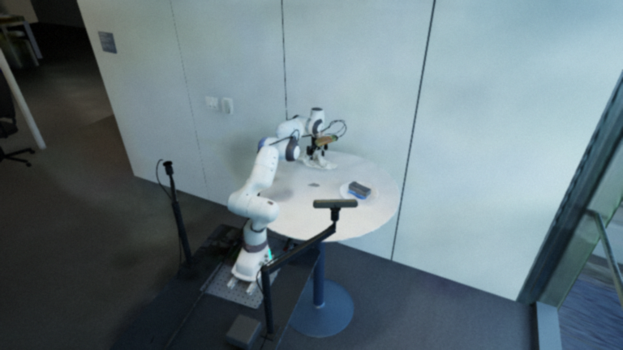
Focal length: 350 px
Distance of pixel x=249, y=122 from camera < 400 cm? Yes.
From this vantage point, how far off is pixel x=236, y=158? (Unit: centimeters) 328 cm.
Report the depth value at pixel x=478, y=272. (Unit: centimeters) 273 cm.
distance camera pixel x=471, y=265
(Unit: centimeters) 272 cm.
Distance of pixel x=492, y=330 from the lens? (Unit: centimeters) 250 cm.
